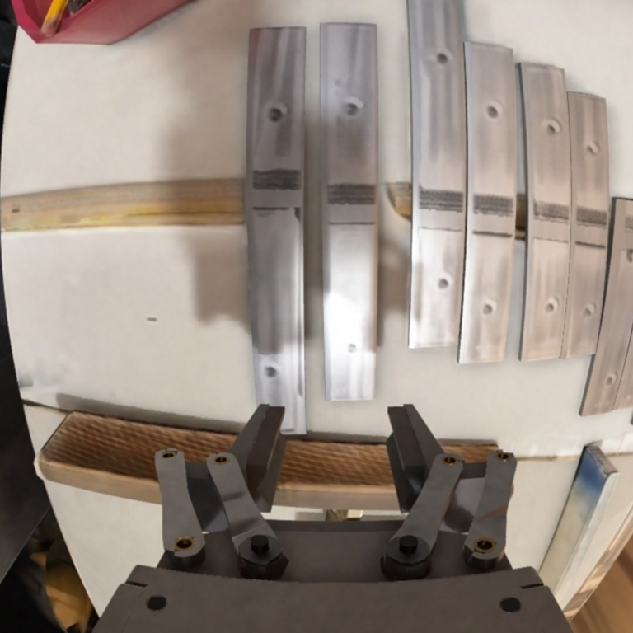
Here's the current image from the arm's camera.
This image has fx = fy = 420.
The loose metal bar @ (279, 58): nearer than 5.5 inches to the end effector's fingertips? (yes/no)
No.
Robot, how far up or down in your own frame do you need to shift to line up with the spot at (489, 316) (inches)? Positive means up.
+1.6
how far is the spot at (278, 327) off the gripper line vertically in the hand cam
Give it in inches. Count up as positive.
+1.3
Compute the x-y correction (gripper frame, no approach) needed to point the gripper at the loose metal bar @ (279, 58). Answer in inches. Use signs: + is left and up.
+1.3, +7.6
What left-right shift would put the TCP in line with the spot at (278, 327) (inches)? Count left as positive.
+1.4
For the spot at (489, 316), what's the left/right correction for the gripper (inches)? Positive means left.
-3.9
